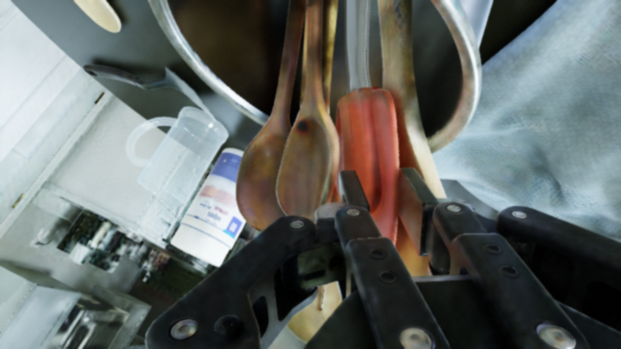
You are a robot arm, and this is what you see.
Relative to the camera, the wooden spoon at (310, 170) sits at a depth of 20.4 cm.
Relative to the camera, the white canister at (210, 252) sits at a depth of 67.6 cm.
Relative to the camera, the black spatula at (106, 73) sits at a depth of 64.9 cm.
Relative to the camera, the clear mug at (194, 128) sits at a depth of 63.8 cm.
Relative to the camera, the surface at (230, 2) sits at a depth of 20.9 cm.
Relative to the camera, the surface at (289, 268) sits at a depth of 11.7 cm.
